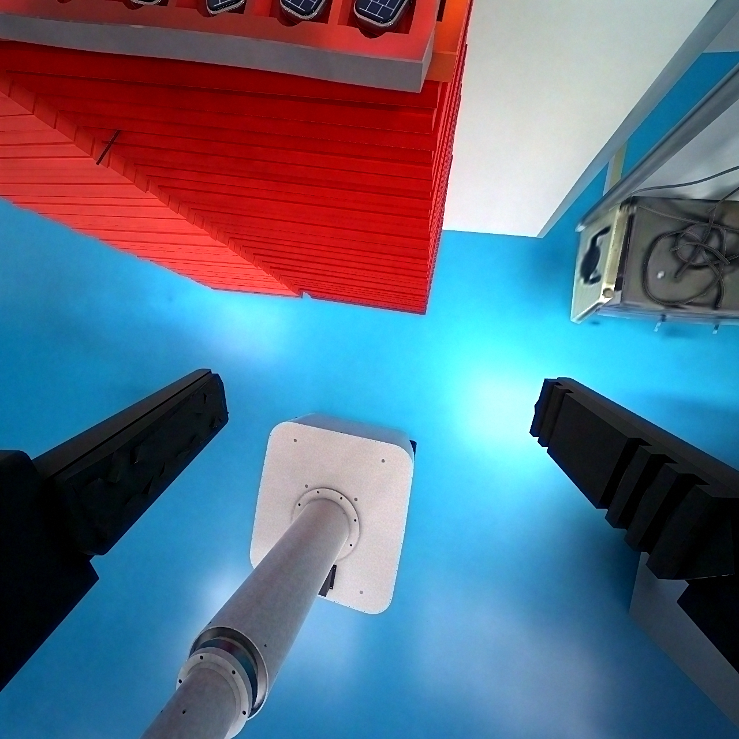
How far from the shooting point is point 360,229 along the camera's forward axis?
0.568 m

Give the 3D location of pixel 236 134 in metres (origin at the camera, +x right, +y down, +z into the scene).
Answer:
(-0.186, -0.329, 0.375)

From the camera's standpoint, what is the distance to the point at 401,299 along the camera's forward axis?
1.031 m

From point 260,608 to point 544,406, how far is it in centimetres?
68.4

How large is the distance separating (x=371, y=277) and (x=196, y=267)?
2.478 feet

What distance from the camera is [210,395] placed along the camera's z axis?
0.065 m

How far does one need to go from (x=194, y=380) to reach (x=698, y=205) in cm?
150.2

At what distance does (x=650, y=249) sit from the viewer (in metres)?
0.905

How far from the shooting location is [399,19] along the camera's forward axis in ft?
0.755

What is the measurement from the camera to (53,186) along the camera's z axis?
60.4 centimetres

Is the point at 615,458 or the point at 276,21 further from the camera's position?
the point at 276,21

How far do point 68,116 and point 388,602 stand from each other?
137.3 centimetres

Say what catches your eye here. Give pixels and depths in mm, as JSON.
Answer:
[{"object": "grey container", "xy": [625, 234], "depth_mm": 939}, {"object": "black cable", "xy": [721, 284], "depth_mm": 863}, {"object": "red trays", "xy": [357, 246], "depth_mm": 656}]

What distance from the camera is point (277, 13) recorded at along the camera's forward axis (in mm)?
251

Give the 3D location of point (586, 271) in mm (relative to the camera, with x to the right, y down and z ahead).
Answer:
(847, -384, 1047)

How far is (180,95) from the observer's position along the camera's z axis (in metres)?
0.327

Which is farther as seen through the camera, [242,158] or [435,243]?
[435,243]

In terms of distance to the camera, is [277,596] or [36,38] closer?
[36,38]
